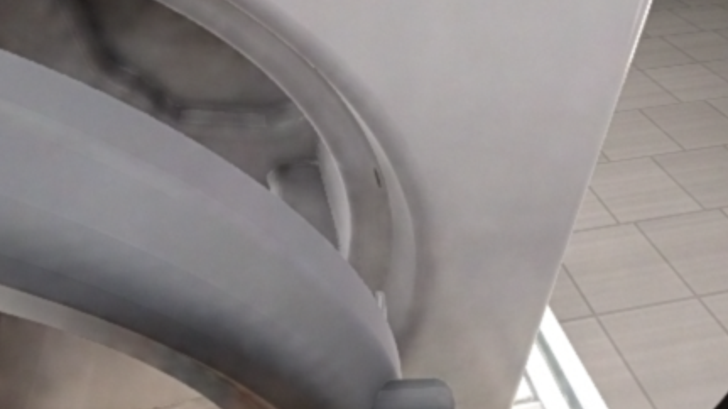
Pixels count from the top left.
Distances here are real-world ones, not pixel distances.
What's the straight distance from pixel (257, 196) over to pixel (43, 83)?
36 mm
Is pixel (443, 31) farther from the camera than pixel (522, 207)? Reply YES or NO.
NO
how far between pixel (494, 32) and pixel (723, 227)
1882 mm
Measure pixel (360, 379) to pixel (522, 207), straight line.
80 mm
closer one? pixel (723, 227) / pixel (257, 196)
pixel (257, 196)
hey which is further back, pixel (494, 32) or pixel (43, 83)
pixel (494, 32)
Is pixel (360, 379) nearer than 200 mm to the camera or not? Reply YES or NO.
YES
